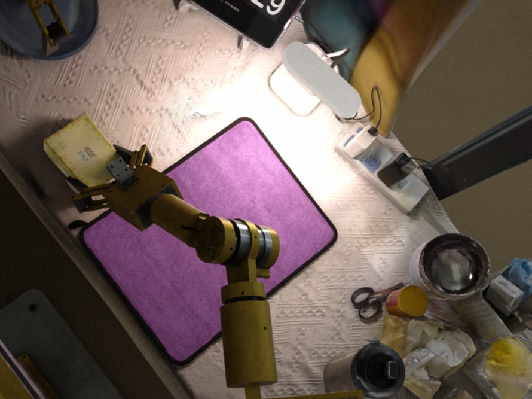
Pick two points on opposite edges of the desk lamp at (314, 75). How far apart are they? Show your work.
True size ≈ 12.1 cm
Edges: (314, 108), (315, 43)
Size in the image = √((315 − 314)² + (108 − 43)²) = 65 px
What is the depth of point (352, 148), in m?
1.314
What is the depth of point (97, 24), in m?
1.253
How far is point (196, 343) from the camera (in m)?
1.216
